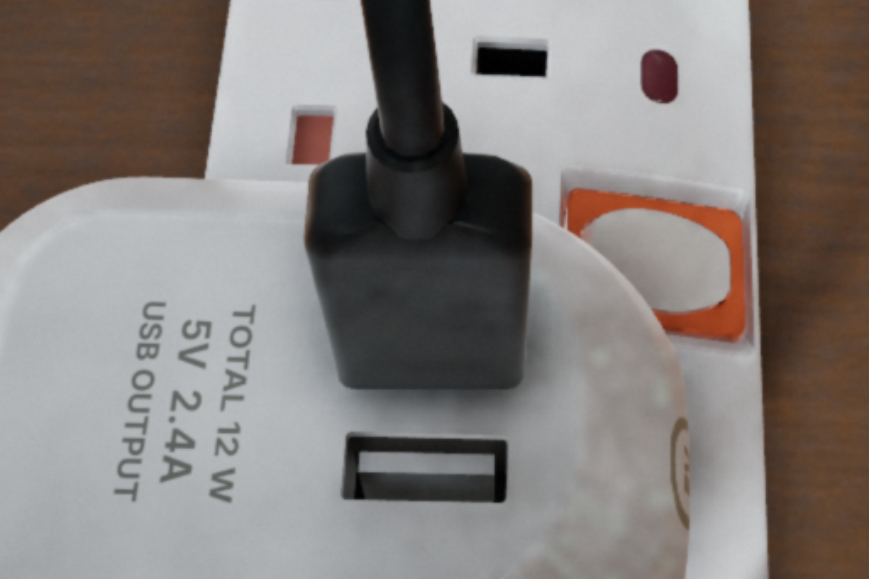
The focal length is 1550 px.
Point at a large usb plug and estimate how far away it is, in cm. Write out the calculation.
Location: (453, 317)
Opposite edges: (305, 245), (531, 245)
Size in the image = 531 - 305 = 226 px
Actual size ≈ 1.5 cm
Depth = focal length × actual size / size in the image = 1550 × 1.5 / 226 = 10.3 cm
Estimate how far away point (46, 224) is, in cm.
13.5
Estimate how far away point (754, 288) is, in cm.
17.7
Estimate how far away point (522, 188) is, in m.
0.106
